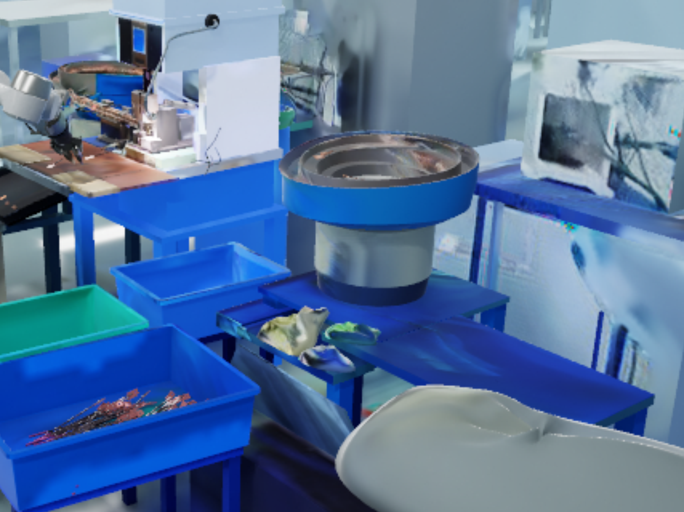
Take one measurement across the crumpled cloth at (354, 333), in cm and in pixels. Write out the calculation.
True size ≈ 11.9 cm
Edge pixels: (328, 329), (377, 337)
Size in pixels = √((377 - 328)² + (337 - 329)²) = 50 px
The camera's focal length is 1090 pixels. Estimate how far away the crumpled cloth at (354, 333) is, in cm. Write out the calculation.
Distance from the camera = focal length × true size / size in pixels = 1090 × 11.9 / 50 = 259.4 cm
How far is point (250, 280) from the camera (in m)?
3.01
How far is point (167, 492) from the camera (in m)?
2.84
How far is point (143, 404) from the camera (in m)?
2.57
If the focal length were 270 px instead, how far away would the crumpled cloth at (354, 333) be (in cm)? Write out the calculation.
Distance from the camera = focal length × true size / size in pixels = 270 × 11.9 / 50 = 64.3 cm
